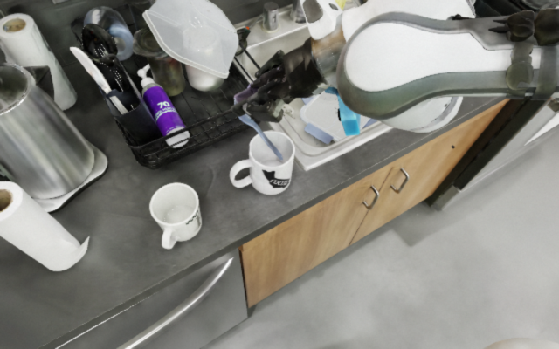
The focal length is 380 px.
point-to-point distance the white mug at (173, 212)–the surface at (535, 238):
1.67 m.
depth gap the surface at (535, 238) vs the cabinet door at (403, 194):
0.37 m.
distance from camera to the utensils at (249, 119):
0.66 m.
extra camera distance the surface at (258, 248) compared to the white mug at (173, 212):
0.17 m.
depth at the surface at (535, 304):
1.56 m.
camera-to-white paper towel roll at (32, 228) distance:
0.56 m.
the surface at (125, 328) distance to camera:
0.76 m.
